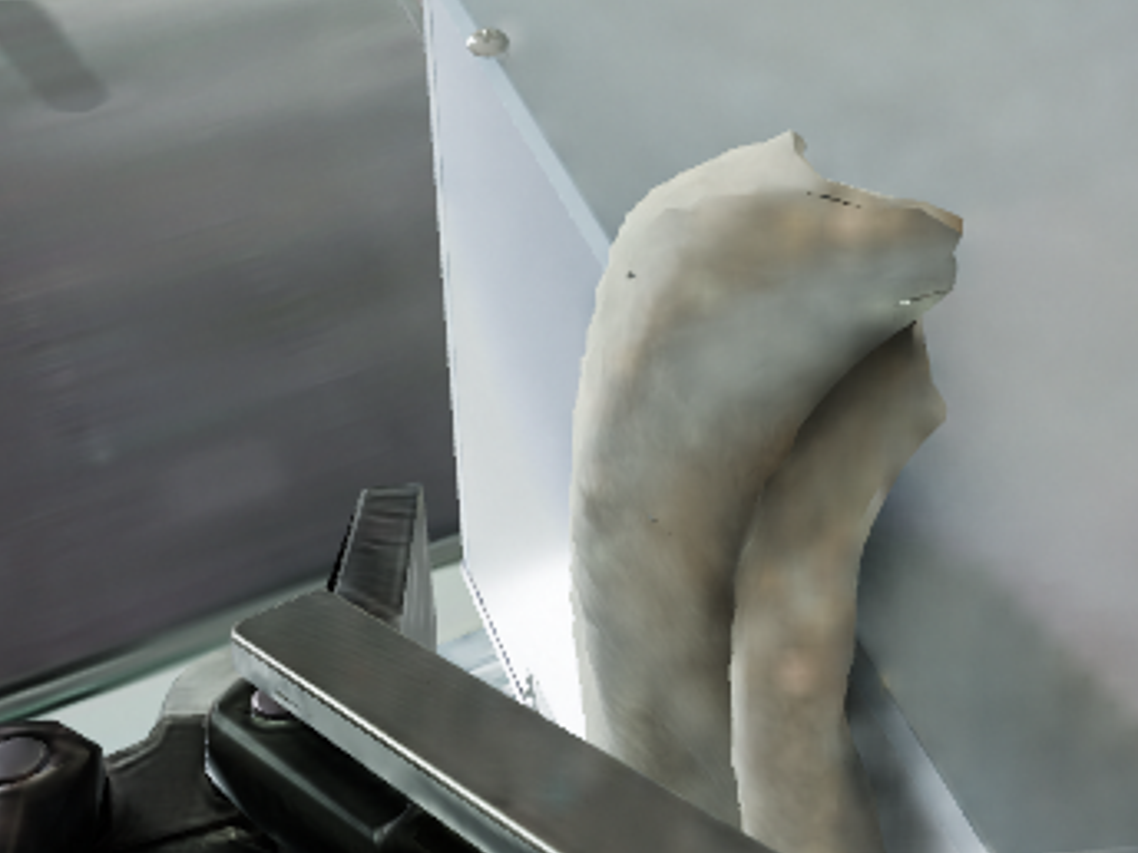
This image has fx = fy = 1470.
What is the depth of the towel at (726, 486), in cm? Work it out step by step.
Real span ≈ 4.2 cm
Opposite edges: (572, 465), (879, 507)
Apparent span = √((879 − 572)² + (507 − 465)²) = 310 px
Distance = focal length × real span / apparent span = 1470 × 4.2 / 310 = 19.9 cm
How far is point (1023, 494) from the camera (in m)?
0.209
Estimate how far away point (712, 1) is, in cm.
28.4
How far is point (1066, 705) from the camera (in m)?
0.188
